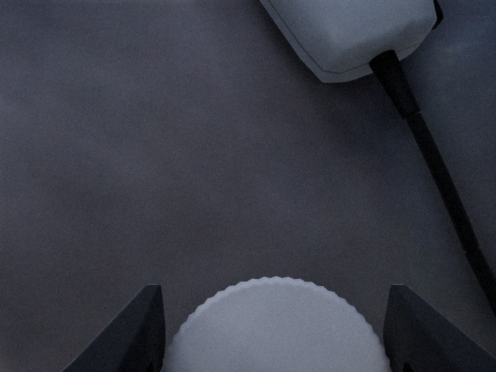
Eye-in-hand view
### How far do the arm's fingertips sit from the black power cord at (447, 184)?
approximately 3.8 inches

